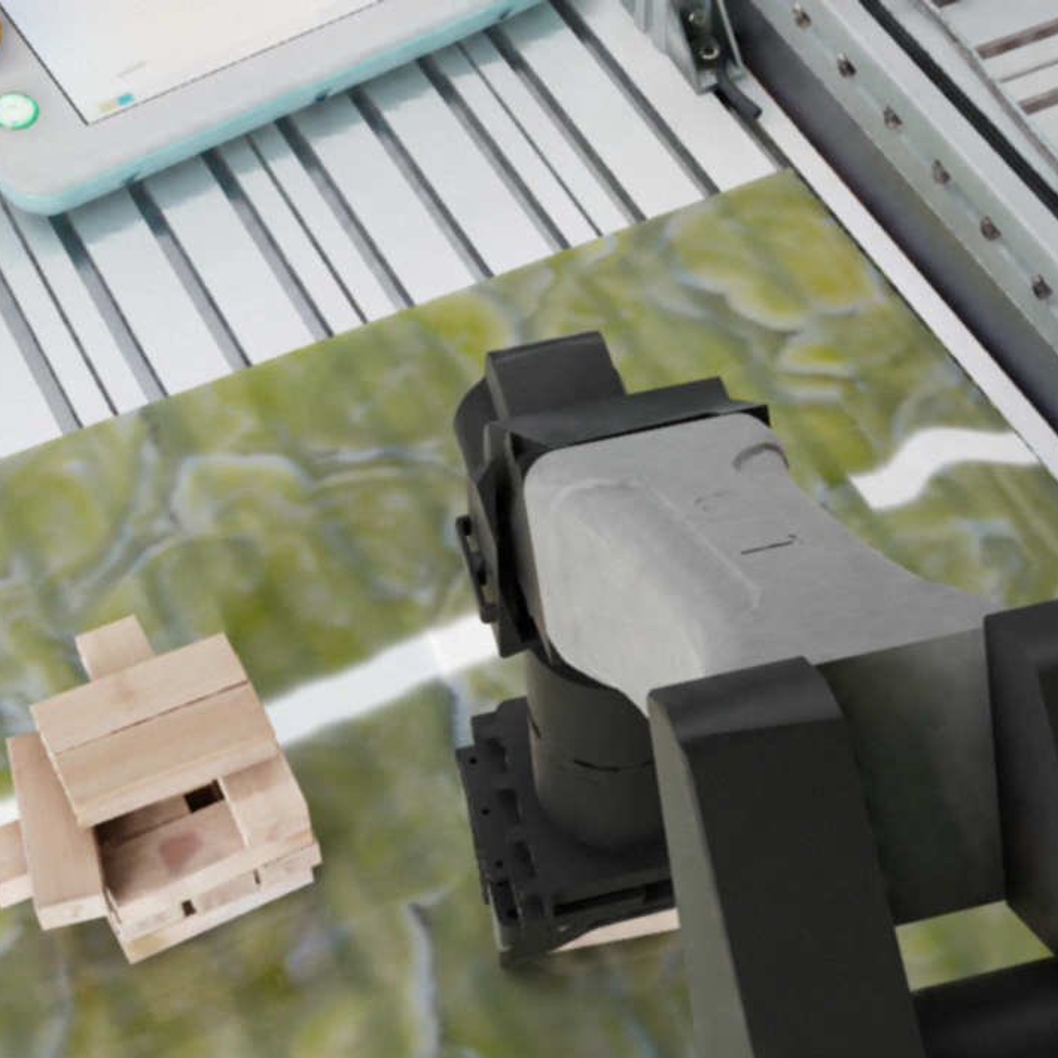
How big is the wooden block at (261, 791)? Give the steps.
True size ≈ 2.9 cm
Edges: (249, 765), (282, 838)
Size in pixels = √((282 - 249)² + (838 - 765)²) = 80 px
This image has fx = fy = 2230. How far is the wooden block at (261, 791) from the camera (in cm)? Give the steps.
Distance = focal length × true size / size in pixels = 2230 × 2.9 / 80 = 80.8 cm
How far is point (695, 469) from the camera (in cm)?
52.7
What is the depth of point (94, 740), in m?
0.790
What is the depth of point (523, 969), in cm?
82.2
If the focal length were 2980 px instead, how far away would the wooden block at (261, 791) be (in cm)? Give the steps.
Distance = focal length × true size / size in pixels = 2980 × 2.9 / 80 = 108.0 cm
